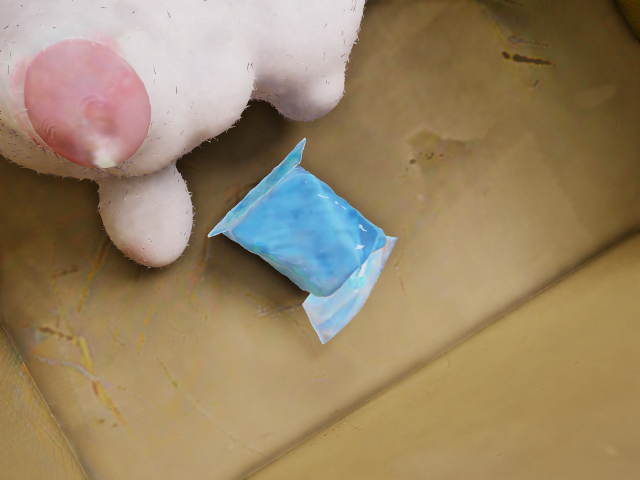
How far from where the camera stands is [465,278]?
0.557ft

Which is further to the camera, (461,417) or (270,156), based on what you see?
(270,156)

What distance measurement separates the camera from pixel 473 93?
174 millimetres

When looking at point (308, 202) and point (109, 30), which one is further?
point (308, 202)

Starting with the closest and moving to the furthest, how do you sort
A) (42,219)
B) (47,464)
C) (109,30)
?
1. (109,30)
2. (47,464)
3. (42,219)

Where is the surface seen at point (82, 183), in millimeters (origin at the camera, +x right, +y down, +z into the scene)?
(-75, -18, 160)

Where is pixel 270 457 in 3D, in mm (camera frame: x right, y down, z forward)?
(-16, 69, 160)

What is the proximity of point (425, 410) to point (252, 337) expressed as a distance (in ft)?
0.193

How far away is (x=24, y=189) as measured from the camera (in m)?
0.158

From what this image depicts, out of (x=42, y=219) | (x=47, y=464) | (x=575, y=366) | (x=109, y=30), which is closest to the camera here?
(x=109, y=30)

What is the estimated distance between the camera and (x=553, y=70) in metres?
0.177

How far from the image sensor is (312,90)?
128 millimetres

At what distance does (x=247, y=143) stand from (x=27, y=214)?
0.234ft

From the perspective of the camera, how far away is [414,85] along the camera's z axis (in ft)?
0.565

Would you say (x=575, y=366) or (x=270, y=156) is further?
(x=270, y=156)

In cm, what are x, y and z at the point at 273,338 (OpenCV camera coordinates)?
(-1.5, 3.1, 16.2)

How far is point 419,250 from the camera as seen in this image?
6.65 inches

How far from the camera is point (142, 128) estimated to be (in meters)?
0.092

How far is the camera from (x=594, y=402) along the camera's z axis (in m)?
0.094

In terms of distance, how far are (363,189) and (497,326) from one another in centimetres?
6.2

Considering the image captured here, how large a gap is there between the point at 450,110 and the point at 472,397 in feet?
0.315

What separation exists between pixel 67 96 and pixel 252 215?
66 millimetres

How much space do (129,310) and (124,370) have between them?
0.73 inches
